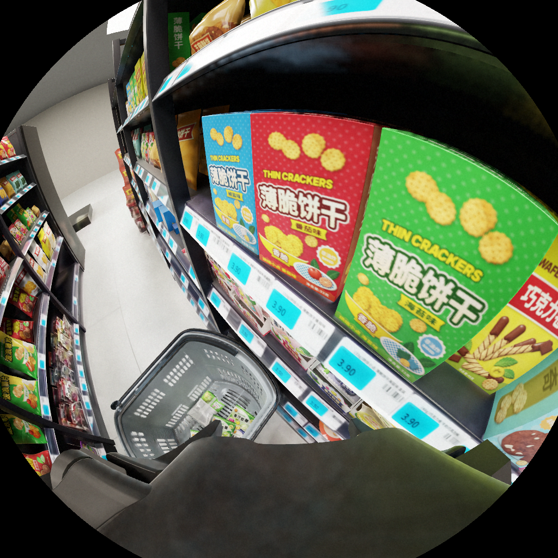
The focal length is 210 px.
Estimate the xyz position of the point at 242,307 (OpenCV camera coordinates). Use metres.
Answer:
(-0.074, 0.057, 0.422)

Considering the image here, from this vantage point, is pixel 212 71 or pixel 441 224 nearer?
pixel 441 224

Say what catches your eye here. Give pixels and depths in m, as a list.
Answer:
- snack packet (73, 408): 0.503 m
- grey shopping basket (169, 356): 0.572 m
- green snack box (436, 289): 0.092 m

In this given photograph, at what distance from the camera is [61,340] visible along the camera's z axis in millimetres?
703

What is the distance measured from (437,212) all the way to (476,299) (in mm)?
48

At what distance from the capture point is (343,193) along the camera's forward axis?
0.125 meters

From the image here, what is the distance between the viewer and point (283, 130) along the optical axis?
122mm

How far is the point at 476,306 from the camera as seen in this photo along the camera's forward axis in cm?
7.4

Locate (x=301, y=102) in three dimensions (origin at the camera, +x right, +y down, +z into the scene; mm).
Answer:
(56, -445, 410)

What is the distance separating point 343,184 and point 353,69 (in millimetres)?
170

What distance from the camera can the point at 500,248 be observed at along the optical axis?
0.055 meters

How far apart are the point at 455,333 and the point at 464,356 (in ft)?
0.244

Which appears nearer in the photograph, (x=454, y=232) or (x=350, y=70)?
(x=454, y=232)

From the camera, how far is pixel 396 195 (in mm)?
89

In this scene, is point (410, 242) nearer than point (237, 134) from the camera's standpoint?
Yes

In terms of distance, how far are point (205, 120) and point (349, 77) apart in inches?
7.91

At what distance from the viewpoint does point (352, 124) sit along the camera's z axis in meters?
0.092

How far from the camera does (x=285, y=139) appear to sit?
126 mm
